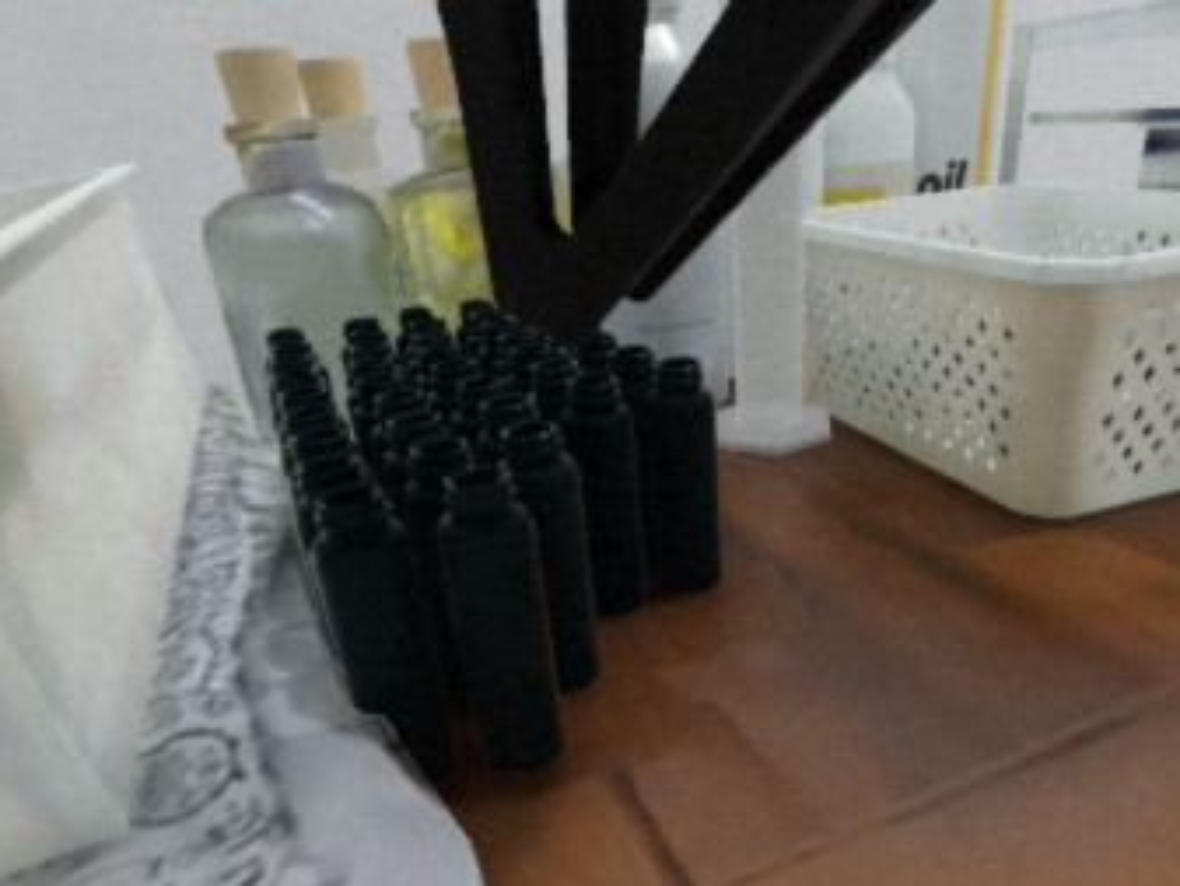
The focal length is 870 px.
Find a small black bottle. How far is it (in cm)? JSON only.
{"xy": [477, 502], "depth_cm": 15.9}
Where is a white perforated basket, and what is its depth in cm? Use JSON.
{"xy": [1048, 443], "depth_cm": 25.9}
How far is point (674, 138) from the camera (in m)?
0.103
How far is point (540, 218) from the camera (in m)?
0.119
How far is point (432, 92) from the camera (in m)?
0.333
